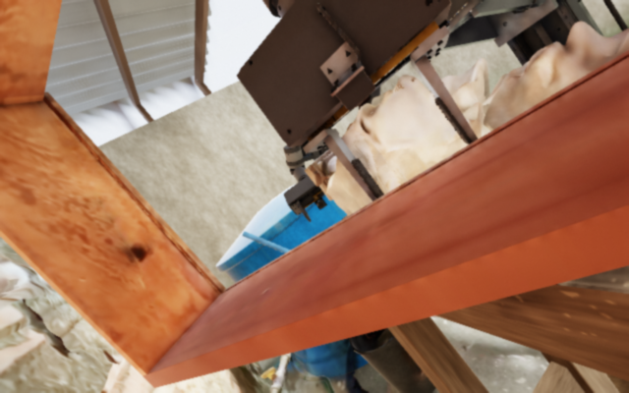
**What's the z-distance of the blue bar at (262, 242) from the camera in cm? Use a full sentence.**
The image puts the blue bar at (262, 242) at a depth of 104.4 centimetres.

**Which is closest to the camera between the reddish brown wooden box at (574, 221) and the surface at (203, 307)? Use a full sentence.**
For the reddish brown wooden box at (574, 221) versus the surface at (203, 307), closer to the camera is the reddish brown wooden box at (574, 221).

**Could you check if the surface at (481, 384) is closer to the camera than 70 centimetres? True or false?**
True.

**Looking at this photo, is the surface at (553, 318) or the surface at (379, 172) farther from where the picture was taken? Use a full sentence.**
Between the surface at (379, 172) and the surface at (553, 318), the one that lies farther from the camera is the surface at (379, 172).

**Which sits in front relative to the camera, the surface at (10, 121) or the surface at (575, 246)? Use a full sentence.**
Between the surface at (575, 246) and the surface at (10, 121), the nearer to the camera turns out to be the surface at (575, 246).

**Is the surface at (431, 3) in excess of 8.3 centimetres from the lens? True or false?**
True.

